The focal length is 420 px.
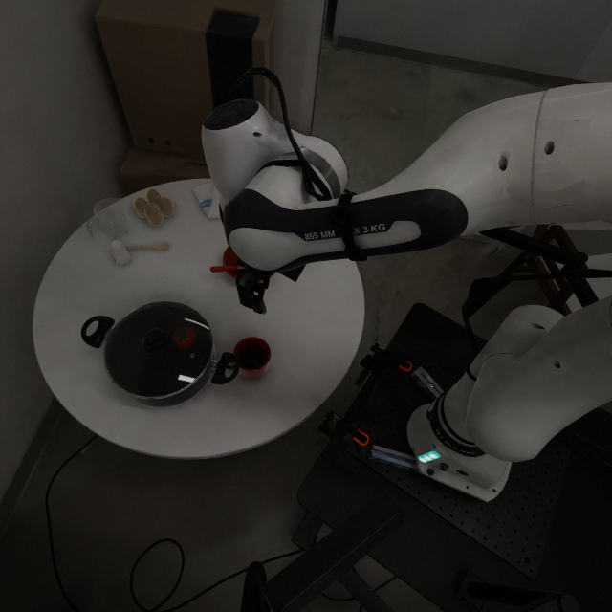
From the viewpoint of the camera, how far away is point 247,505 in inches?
63.14

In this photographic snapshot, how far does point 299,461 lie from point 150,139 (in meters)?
1.44

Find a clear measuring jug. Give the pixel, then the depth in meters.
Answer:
(115, 222), 1.208 meters

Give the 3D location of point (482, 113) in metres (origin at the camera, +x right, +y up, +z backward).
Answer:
(0.149, 0.163, -0.354)

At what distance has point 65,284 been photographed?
1.17 metres

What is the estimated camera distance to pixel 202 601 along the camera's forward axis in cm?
144.0

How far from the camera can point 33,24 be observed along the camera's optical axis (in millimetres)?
1182

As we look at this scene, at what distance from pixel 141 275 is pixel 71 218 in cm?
55.2

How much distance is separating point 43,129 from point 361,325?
1148mm

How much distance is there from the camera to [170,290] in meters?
1.19

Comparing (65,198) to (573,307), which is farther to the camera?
(573,307)

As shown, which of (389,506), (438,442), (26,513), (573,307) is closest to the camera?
(389,506)

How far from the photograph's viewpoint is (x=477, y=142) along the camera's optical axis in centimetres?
34.0

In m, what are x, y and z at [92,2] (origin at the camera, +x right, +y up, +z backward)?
(-0.717, 1.019, -1.408)

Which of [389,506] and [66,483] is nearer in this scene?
[389,506]

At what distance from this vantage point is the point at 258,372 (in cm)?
103.1

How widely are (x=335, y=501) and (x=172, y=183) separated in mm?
1095

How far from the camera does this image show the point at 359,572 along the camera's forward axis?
1.52m

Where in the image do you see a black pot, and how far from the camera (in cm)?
[228, 358], 98.1 cm
